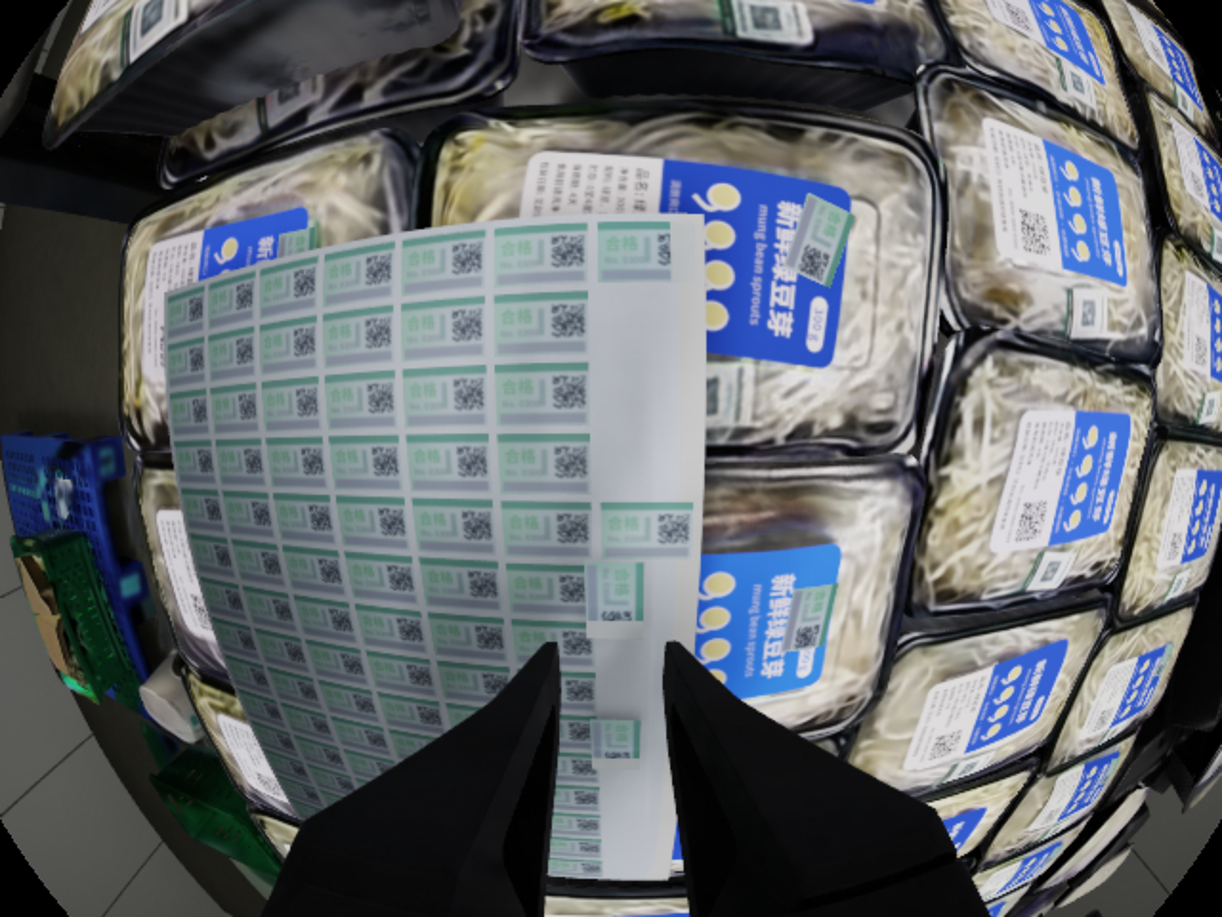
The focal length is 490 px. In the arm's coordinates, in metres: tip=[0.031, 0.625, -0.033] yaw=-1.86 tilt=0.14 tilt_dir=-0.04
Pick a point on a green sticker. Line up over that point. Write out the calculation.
Green sticker: at (606, 619)
Where the gripper would land: (613, 600)
Offset right in the image ≈ -0.003 m
Offset up in the image ≈ -0.007 m
Image right, in the arm's axes = (cos(yaw), sin(yaw)) = (cos(-1.86), sin(-1.86)) = (-0.285, -0.958)
Image up, in the arm's axes = (-sin(yaw), cos(yaw)) = (0.958, -0.285)
Move = offset right × image right + offset up × image up = -0.003 × (-0.285, -0.958) + (-0.007) × (0.958, -0.285) = (-0.006, 0.005) m
Target = tip + move = (0.031, 0.625) + (-0.006, 0.005) = (0.025, 0.630) m
Distance to move = √((-0.006)² + 0.005²) = 0.008 m
Lined up already (within 0.02 m)? 0.008 < 0.02, so yes
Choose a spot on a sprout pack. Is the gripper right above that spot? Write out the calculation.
Sprout pack: at (1054, 789)
Where the gripper would land: (613, 600)
Offset right in the image ≈ 0.331 m
Offset up in the image ≈ -0.217 m
Image right, in the arm's axes = (cos(yaw), sin(yaw)) = (cos(-1.86), sin(-1.86)) = (-0.285, -0.958)
Image up, in the arm's axes = (-sin(yaw), cos(yaw)) = (0.958, -0.285)
Move = offset right × image right + offset up × image up = 0.331 × (-0.285, -0.958) + (-0.217) × (0.958, -0.285) = (-0.302, -0.255) m
Target = tip + move = (0.031, 0.625) + (-0.302, -0.255) = (-0.271, 0.370) m
Distance to move = √((-0.302)² + (-0.255)²) = 0.395 m
Lined up (within 0.02 m)? 0.395 ≥ 0.02, so no
